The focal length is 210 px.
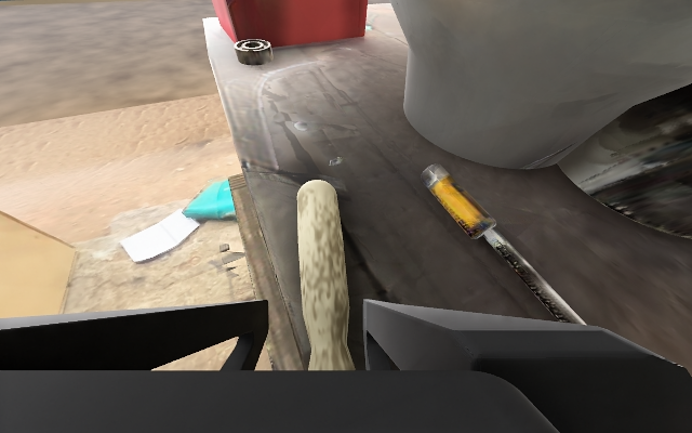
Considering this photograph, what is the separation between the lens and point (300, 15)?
27.9cm

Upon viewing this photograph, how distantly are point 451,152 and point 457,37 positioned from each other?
0.078m

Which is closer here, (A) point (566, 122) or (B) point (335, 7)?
(A) point (566, 122)

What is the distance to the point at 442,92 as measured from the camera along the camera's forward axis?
0.145 meters

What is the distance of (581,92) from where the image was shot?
10.5 centimetres

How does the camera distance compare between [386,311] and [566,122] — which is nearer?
[386,311]

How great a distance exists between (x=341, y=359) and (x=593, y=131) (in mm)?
197

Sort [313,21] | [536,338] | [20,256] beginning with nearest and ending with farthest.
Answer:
1. [536,338]
2. [313,21]
3. [20,256]

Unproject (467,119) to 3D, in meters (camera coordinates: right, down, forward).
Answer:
(0.081, -0.065, 0.144)

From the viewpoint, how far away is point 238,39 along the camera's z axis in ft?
0.876

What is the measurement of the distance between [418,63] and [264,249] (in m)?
0.171

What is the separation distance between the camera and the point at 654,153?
0.378 feet

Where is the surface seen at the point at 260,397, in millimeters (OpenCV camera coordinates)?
(-6, 12, 15)

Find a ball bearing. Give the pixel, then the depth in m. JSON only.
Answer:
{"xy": [248, 49], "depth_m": 0.246}

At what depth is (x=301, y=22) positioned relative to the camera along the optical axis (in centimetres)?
28.4

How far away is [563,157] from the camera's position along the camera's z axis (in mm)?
160

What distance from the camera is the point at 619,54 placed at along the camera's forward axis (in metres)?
0.084
